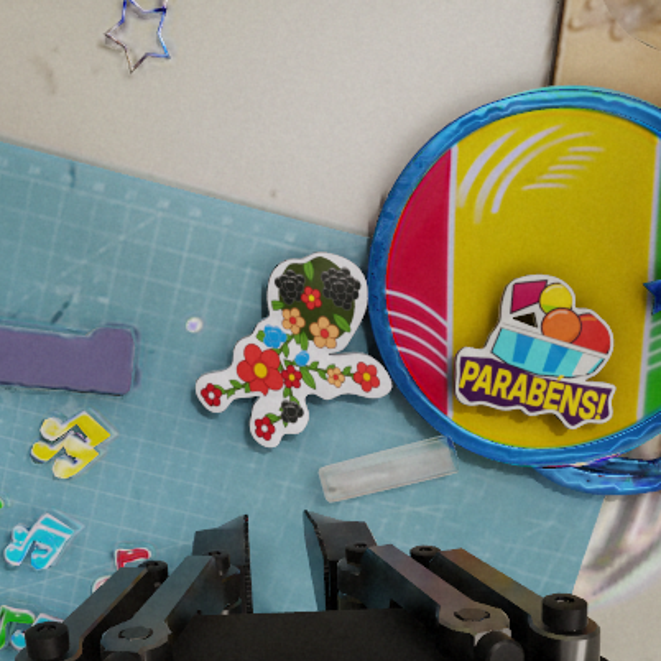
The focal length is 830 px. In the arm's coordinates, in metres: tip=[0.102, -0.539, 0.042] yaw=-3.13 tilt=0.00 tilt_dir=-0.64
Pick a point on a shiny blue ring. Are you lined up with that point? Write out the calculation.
Shiny blue ring: at (653, 464)
Going straight down, the gripper lands at: (271, 494)
Error right in the image ≈ 0.120 m
Error up in the image ≈ 0.006 m
Image right, in the arm's axes = (cos(yaw), sin(yaw)) = (cos(-3.13), sin(-3.13)) = (-1.000, -0.012)
Image up, in the arm's axes = (-sin(yaw), cos(yaw)) = (0.012, -1.000)
Move = error right * image right + error up * image up = 0.120 * (-1.000, -0.012) + 0.006 * (0.012, -1.000) = (-0.120, -0.007) m
Goal = tip + move = (0.102, -0.539) + (-0.120, -0.007) = (-0.018, -0.546) m
Distance to move = sqrt((-0.120)^2 + (-0.007)^2) = 0.120 m
Lined up (within 0.02 m)? 0.120 >= 0.02, so no
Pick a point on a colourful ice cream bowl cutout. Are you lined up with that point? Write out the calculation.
Colourful ice cream bowl cutout: at (505, 380)
Going straight down, the gripper lands at: (271, 494)
Error right in the image ≈ 0.072 m
Error up in the image ≈ 0.035 m
Image right, in the arm's axes = (cos(yaw), sin(yaw)) = (cos(-3.13), sin(-3.13)) = (-1.000, -0.012)
Image up, in the arm's axes = (-sin(yaw), cos(yaw)) = (0.012, -1.000)
Move = error right * image right + error up * image up = 0.072 * (-1.000, -0.012) + 0.035 * (0.012, -1.000) = (-0.072, -0.036) m
Goal = tip + move = (0.102, -0.539) + (-0.072, -0.036) = (0.030, -0.575) m
Distance to move = sqrt((-0.072)^2 + (-0.036)^2) = 0.080 m
Lined up (within 0.02 m)? 0.080 >= 0.02, so no
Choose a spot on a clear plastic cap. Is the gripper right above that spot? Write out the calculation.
Clear plastic cap: at (406, 457)
Going straight down, the gripper lands at: (271, 494)
Error right in the image ≈ 0.042 m
Error up in the image ≈ 0.013 m
Image right, in the arm's axes = (cos(yaw), sin(yaw)) = (cos(-3.13), sin(-3.13)) = (-1.000, -0.012)
Image up, in the arm's axes = (-sin(yaw), cos(yaw)) = (0.012, -1.000)
Move = error right * image right + error up * image up = 0.042 * (-1.000, -0.012) + 0.013 * (0.012, -1.000) = (-0.042, -0.014) m
Goal = tip + move = (0.102, -0.539) + (-0.042, -0.014) = (0.060, -0.553) m
Distance to move = sqrt((-0.042)^2 + (-0.014)^2) = 0.044 m
Lined up (within 0.02 m)? 0.044 >= 0.02, so no
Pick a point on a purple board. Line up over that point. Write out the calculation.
Purple board: at (112, 349)
Going straight down, the gripper lands at: (271, 494)
Error right in the image ≈ -0.047 m
Error up in the image ≈ 0.050 m
Image right, in the arm's axes = (cos(yaw), sin(yaw)) = (cos(-3.13), sin(-3.13)) = (-1.000, -0.012)
Image up, in the arm's axes = (-sin(yaw), cos(yaw)) = (0.012, -1.000)
Move = error right * image right + error up * image up = -0.047 * (-1.000, -0.012) + 0.050 * (0.012, -1.000) = (0.048, -0.049) m
Goal = tip + move = (0.102, -0.539) + (0.048, -0.049) = (0.150, -0.588) m
Distance to move = sqrt(0.048^2 + (-0.049)^2) = 0.069 m
Lined up to begin with (within 0.02 m)? 0.069 >= 0.02, so no
